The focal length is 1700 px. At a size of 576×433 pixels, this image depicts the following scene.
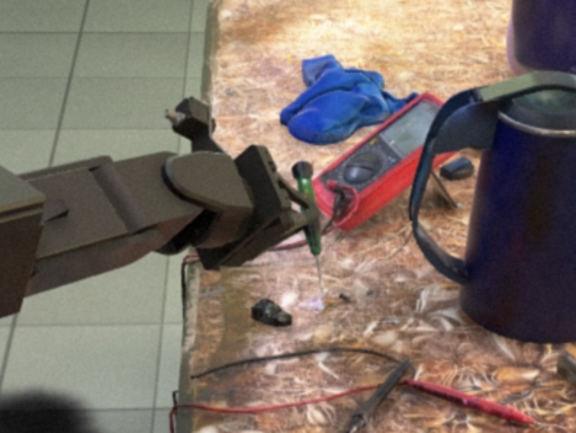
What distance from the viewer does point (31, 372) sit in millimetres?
3388

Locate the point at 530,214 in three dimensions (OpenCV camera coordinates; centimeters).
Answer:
(22.3, -0.2, 156.5)

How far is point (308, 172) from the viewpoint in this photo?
1.53 meters

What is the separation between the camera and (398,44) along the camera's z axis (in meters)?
2.24

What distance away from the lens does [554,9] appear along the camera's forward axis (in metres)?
2.05

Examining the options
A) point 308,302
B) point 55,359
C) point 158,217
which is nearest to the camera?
point 158,217

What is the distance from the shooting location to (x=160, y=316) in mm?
3563

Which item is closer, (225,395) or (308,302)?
(225,395)

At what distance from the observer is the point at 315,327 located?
164.7 centimetres

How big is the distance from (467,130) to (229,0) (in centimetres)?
85.9

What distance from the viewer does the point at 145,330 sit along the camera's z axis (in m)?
3.52

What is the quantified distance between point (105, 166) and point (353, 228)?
1.799ft

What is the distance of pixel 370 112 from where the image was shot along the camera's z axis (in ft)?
6.64

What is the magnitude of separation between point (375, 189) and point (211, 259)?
376mm

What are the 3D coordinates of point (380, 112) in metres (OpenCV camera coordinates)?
(0.110, -0.123, 2.032)

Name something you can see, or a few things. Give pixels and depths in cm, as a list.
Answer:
- red test probe [479, 404]: 151.5 cm
- dark blue kettle [515, 259]: 158.7 cm
- blue cloth rag [321, 115]: 198.8 cm

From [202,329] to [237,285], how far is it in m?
0.09

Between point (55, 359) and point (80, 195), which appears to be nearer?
point (80, 195)
